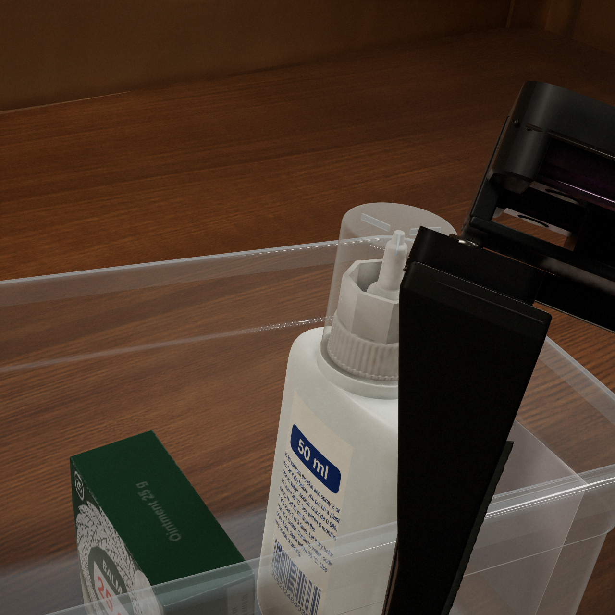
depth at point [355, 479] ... 309 mm
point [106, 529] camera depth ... 315 mm
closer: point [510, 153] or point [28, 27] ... point [510, 153]
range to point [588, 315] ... 202 mm
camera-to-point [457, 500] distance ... 167 mm
